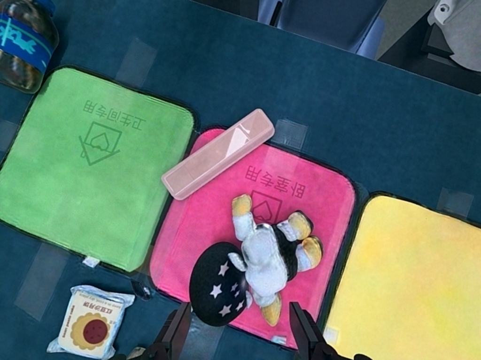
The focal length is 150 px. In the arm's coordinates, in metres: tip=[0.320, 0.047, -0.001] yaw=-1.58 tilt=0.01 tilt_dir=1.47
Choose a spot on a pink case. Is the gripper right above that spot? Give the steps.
Pink case: pixel (207, 164)
Going straight down, the gripper lands at: (240, 273)
Offset right in the image ≈ -0.052 m
Offset up in the image ≈ 0.145 m
Image right, in the arm's axes = (cos(yaw), sin(yaw)) = (cos(-1.58), sin(-1.58)) = (-0.009, -1.000)
Image up, in the arm's axes = (-sin(yaw), cos(yaw)) = (1.000, -0.009)
Move = offset right × image right + offset up × image up = -0.052 × (-0.009, -1.000) + 0.145 × (1.000, -0.009) = (0.145, 0.051) m
Target = tip + move = (0.320, 0.047) + (0.145, 0.051) = (0.465, 0.098) m
Length of the move = √(0.145² + 0.051²) = 0.154 m
Lined up (within 0.02 m)? 0.154 ≥ 0.02, so no
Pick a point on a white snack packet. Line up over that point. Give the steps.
White snack packet: pixel (93, 321)
Going straight down, the gripper lands at: (240, 273)
Offset right in the image ≈ -0.222 m
Offset up in the image ≈ -0.094 m
Image right, in the arm's axes = (cos(yaw), sin(yaw)) = (cos(-1.58), sin(-1.58)) = (-0.009, -1.000)
Image up, in the arm's axes = (-sin(yaw), cos(yaw)) = (1.000, -0.009)
Move = offset right × image right + offset up × image up = -0.222 × (-0.009, -1.000) + (-0.094) × (1.000, -0.009) = (-0.092, 0.223) m
Target = tip + move = (0.320, 0.047) + (-0.092, 0.223) = (0.228, 0.270) m
Length of the move = √((-0.092)² + 0.223²) = 0.241 m
Lined up before the move (within 0.02 m)? 0.241 ≥ 0.02, so no
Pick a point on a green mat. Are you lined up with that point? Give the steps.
Green mat: pixel (108, 214)
Going straight down, the gripper lands at: (240, 273)
Offset right in the image ≈ -0.224 m
Offset up in the image ≈ 0.063 m
Image right, in the arm's axes = (cos(yaw), sin(yaw)) = (cos(-1.58), sin(-1.58)) = (-0.009, -1.000)
Image up, in the arm's axes = (-sin(yaw), cos(yaw)) = (1.000, -0.009)
Move = offset right × image right + offset up × image up = -0.224 × (-0.009, -1.000) + 0.063 × (1.000, -0.009) = (0.065, 0.223) m
Target = tip + move = (0.320, 0.047) + (0.065, 0.223) = (0.385, 0.270) m
Length of the move = √(0.065² + 0.223²) = 0.232 m
Lined up (within 0.02 m)? 0.232 ≥ 0.02, so no
